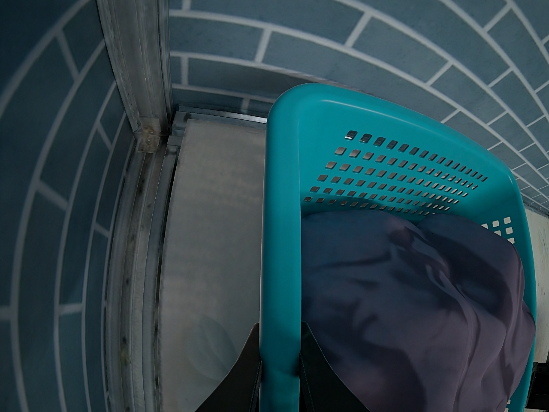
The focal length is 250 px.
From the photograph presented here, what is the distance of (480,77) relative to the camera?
154 mm

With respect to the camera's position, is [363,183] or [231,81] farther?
[231,81]

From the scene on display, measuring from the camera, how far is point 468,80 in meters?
0.16

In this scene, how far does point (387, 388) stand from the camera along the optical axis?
7.6 cm

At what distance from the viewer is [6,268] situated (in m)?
0.06

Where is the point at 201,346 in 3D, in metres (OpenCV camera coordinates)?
(-0.051, 0.100, 0.150)

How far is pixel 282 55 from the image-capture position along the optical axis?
0.569 feet

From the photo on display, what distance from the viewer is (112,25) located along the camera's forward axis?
10.5 centimetres

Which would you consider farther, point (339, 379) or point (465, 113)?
point (465, 113)

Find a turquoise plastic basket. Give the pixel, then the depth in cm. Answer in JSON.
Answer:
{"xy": [297, 165], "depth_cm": 9.1}

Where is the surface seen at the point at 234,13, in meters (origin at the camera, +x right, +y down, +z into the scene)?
(-0.028, -0.136, 0.135)

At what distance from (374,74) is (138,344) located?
313 millimetres

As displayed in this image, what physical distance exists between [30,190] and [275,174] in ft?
0.38

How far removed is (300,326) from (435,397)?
75 mm

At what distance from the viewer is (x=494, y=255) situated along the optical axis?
0.13 meters

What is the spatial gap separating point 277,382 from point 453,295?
3.90 inches

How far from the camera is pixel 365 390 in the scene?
0.256 ft

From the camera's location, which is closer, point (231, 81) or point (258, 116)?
point (231, 81)
